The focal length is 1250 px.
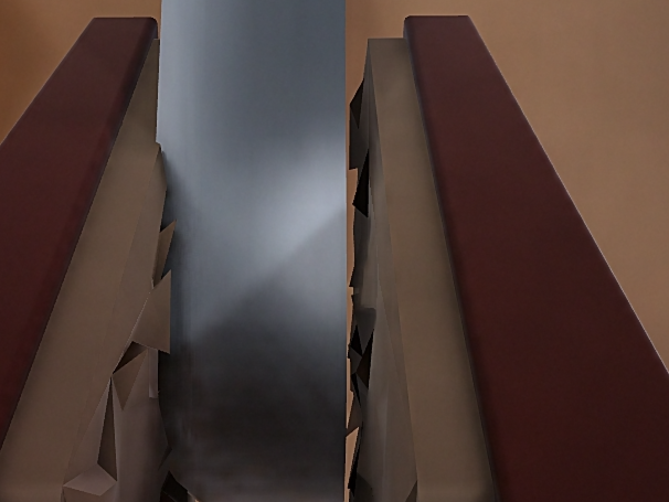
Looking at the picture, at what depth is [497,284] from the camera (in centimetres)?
4.1

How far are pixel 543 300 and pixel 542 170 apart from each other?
0.010 meters

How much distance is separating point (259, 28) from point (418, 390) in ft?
0.072

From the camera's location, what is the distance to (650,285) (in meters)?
0.148

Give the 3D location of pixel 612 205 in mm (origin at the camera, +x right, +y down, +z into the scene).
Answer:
(33, -5, 150)

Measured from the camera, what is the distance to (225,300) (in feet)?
0.162

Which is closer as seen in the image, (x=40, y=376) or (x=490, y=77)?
(x=40, y=376)

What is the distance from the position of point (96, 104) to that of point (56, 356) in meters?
0.020

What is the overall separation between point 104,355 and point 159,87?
1.8 cm

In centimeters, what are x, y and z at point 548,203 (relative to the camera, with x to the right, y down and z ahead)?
(0.8, -0.2, 4.6)

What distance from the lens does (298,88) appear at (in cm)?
5.2

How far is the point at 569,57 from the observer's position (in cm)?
15.5

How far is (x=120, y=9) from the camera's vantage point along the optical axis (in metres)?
0.159

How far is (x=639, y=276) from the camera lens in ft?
0.485

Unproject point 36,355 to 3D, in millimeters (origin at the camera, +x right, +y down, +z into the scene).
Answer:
(-9, 3, 38)

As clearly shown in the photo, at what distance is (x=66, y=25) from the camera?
0.159m

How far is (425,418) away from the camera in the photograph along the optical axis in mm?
35
